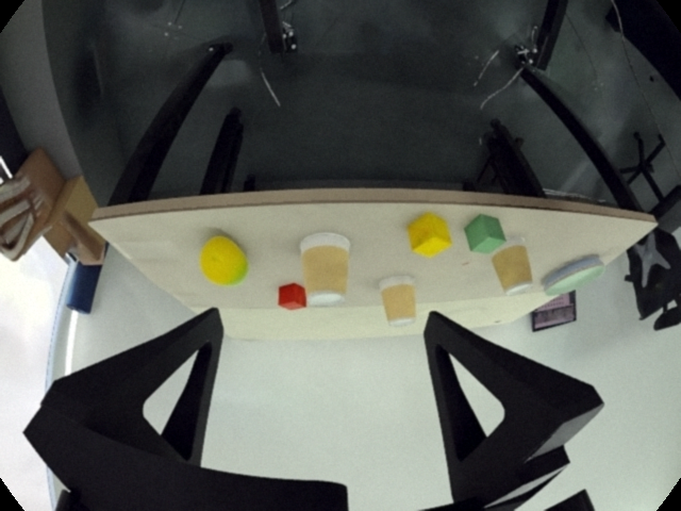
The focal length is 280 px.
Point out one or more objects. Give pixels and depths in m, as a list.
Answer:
- dark blue cylinder [83, 277]: 0.929 m
- paper cup [332, 262]: 0.356 m
- light green bowl [587, 275]: 0.564 m

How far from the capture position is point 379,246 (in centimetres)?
41.0

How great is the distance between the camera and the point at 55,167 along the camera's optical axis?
2.131 ft

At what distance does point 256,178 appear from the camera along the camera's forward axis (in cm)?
132.6

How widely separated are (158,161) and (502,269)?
63.0 centimetres

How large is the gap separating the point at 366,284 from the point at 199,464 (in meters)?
0.48

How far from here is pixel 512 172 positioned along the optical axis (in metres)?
0.95

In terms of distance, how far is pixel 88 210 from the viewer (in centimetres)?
82.8

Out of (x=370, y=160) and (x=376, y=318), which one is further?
(x=370, y=160)

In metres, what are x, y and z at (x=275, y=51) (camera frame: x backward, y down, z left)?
(-0.651, -0.594, 0.191)

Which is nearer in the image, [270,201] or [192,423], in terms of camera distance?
[192,423]

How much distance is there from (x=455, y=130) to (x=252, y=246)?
1.10 m

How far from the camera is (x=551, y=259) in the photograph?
0.49 metres

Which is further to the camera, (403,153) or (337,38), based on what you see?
(403,153)

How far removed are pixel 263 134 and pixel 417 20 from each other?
2.509ft

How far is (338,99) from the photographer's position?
3.167ft

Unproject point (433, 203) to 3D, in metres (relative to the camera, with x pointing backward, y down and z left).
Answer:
(-0.323, -0.063, -0.113)

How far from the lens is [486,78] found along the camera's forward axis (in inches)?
33.17
